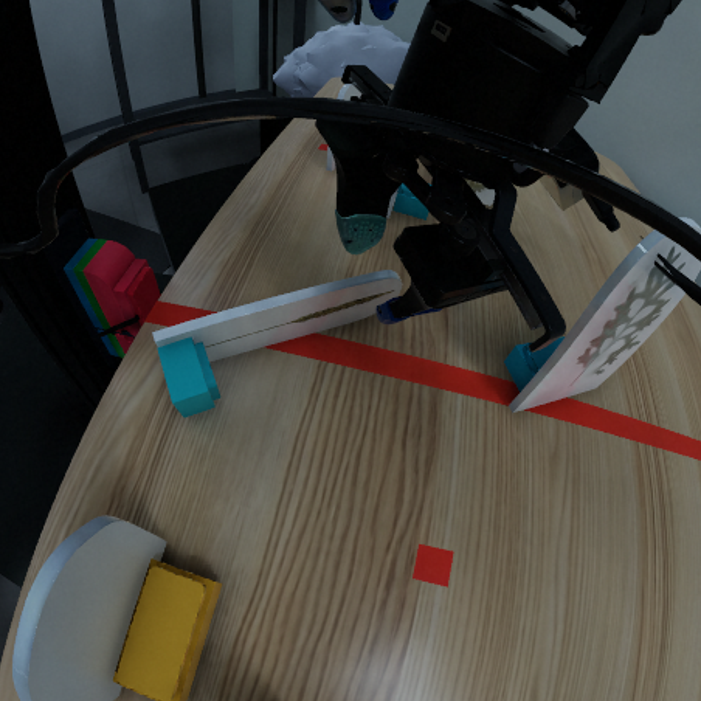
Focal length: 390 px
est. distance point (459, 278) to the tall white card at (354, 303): 10.7 cm
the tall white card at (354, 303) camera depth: 23.4 cm
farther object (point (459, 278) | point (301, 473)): point (301, 473)
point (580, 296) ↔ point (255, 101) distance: 33.9 cm
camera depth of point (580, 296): 32.4 cm
